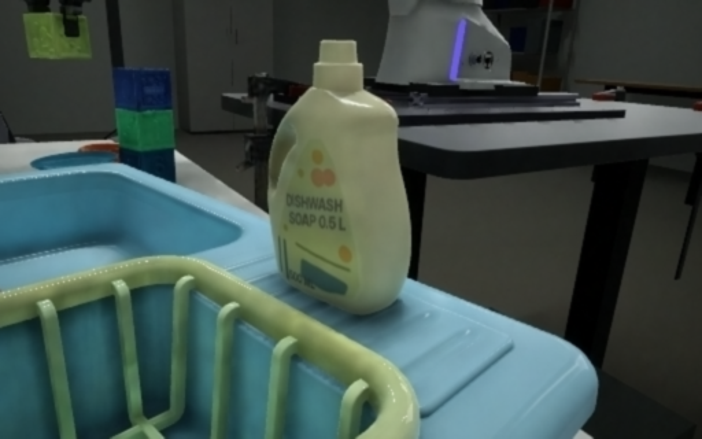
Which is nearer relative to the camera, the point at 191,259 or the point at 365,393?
the point at 365,393

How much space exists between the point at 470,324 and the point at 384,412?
66mm

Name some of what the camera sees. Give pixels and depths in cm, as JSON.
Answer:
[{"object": "green block", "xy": [159, 136], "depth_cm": 71.7}, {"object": "yellow green dish rack", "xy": [394, 399], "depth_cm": 12.7}]

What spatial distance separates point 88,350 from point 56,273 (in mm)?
177

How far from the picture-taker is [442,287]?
2012 millimetres

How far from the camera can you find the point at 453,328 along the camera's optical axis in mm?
176

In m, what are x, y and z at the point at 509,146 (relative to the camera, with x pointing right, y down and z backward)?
(0.145, -0.067, -0.476)

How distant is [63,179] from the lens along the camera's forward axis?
37.6cm

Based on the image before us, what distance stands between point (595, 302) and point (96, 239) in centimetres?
106.6

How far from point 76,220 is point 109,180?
39 millimetres

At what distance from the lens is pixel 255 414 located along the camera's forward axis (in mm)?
179

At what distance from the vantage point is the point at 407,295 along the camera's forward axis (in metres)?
0.199

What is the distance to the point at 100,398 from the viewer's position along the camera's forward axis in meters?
0.206

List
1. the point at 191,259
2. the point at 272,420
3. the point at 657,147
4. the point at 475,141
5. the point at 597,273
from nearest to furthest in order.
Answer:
the point at 272,420, the point at 191,259, the point at 475,141, the point at 657,147, the point at 597,273

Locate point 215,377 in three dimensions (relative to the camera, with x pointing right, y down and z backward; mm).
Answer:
(-48, 56, -183)

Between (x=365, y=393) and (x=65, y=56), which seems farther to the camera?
(x=65, y=56)

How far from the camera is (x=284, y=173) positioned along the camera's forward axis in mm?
188

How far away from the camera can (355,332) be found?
171mm
